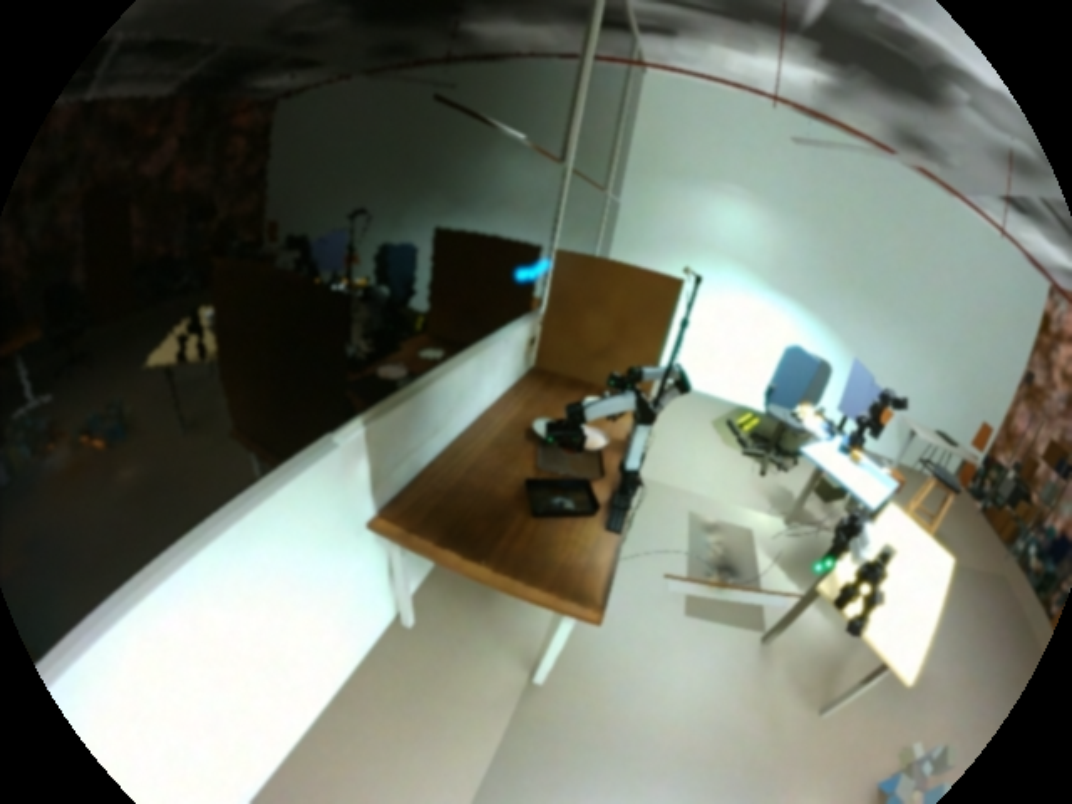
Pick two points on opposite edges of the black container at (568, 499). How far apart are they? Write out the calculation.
Physical span ~ 26.6 cm
Edge pixels: (527, 498), (596, 496)
Apparent span = sqrt((596 - 527)**2 + (498 - 496)**2) = 69 px
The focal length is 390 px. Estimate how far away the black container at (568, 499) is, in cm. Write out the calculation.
Distance from the camera = focal length * physical span / apparent span = 390 * 26.6 / 69 = 150.3 cm
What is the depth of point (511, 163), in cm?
140.9
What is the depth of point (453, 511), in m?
1.313
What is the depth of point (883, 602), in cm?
85.7
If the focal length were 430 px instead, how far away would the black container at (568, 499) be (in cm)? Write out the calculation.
Distance from the camera = focal length * physical span / apparent span = 430 * 26.6 / 69 = 165.8 cm
